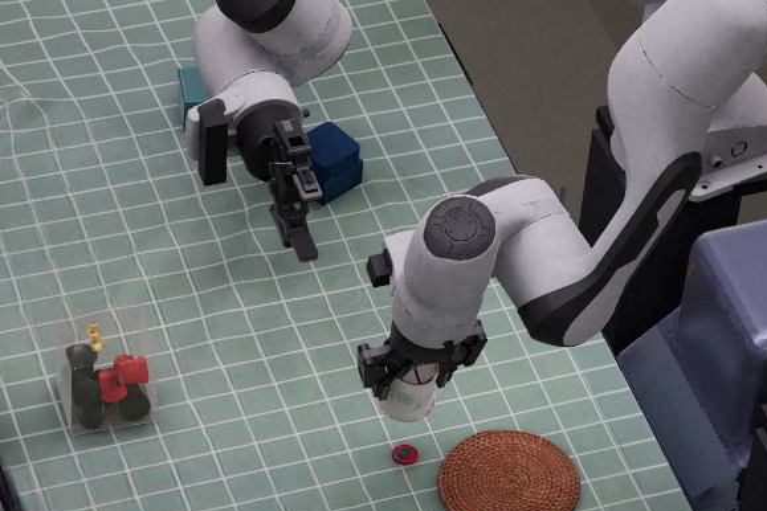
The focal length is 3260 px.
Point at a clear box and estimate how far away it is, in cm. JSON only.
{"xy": [110, 395], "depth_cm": 351.6}
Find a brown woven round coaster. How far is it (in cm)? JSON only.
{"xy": [506, 483], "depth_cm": 353.3}
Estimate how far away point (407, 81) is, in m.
3.972
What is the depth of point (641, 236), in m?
3.169
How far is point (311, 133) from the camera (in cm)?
381.3
